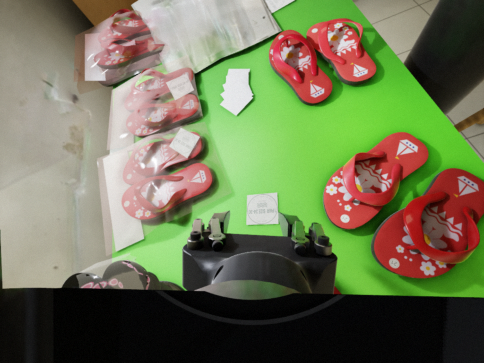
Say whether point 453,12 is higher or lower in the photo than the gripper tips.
Higher
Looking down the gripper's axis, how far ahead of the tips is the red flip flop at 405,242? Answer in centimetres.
0.9
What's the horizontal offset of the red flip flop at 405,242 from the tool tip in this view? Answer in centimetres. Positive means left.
-18.1
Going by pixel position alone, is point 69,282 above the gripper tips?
No
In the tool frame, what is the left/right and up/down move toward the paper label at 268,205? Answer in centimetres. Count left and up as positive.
-2.4, -1.1
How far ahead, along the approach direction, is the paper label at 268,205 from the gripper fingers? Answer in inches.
3.2
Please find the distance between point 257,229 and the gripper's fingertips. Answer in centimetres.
8.3
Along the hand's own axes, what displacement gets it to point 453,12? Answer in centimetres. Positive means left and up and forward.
-27.8, 26.6, 9.5
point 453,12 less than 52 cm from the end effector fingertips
Yes
